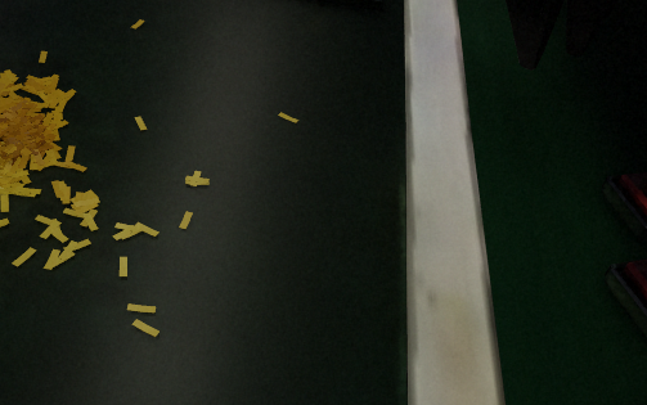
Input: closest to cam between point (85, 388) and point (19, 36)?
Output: From the camera's viewpoint, the closer of point (85, 388) and point (19, 36) is point (85, 388).
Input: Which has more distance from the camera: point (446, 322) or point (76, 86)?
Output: Between point (76, 86) and point (446, 322), the one lying at greater depth is point (76, 86).
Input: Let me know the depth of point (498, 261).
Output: In camera coordinates, point (498, 261) has a depth of 18.5 in.
